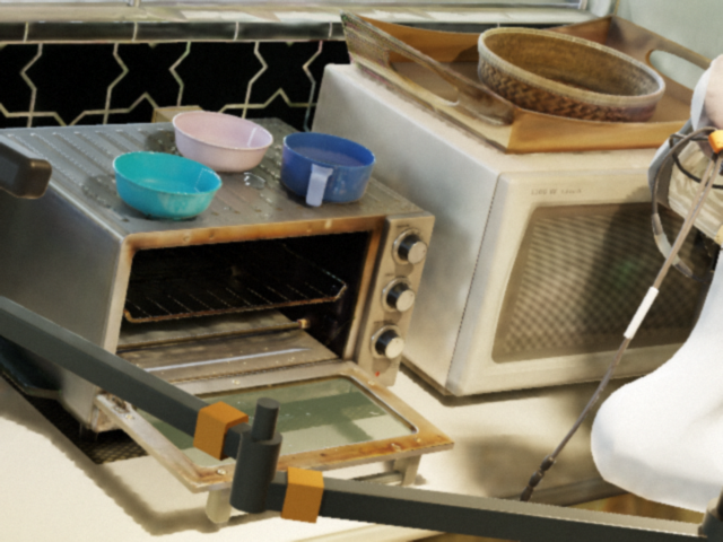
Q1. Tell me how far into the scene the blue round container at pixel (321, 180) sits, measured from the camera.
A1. Its depth is about 7.1 ft.

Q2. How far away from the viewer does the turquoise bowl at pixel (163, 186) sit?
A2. About 7.0 ft from the camera.

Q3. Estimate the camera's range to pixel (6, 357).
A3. 7.1 ft from the camera.

